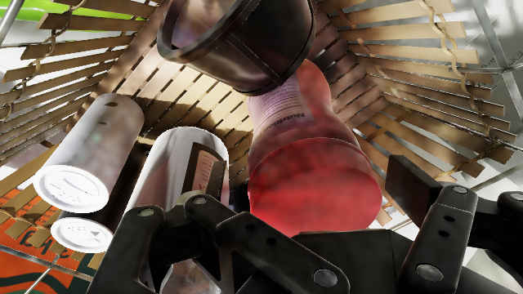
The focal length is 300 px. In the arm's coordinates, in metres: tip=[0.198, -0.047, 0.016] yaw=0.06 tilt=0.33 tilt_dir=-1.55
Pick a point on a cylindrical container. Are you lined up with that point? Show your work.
Cylindrical container: at (105, 151)
Where the gripper would land: (289, 86)
Offset right in the picture ≈ -0.125 m
Offset up in the picture ≈ -0.008 m
Picture right, in the arm's axes = (cos(yaw), sin(yaw)) = (cos(0.06), sin(0.06)) = (0.998, 0.060)
Picture up, in the arm's axes = (-sin(yaw), cos(yaw)) = (-0.060, 0.998)
Move = offset right · picture right + offset up · picture up = -0.125 · (0.998, 0.060) + (-0.008) · (-0.060, 0.998) = (-0.124, -0.015) m
Goal = tip + move = (0.198, -0.047) + (-0.124, -0.015) = (0.074, -0.062) m
Length of the move = √((-0.124)² + (-0.015)²) = 0.125 m
Lined up (within 0.02 m)? 0.125 ≥ 0.02, so no
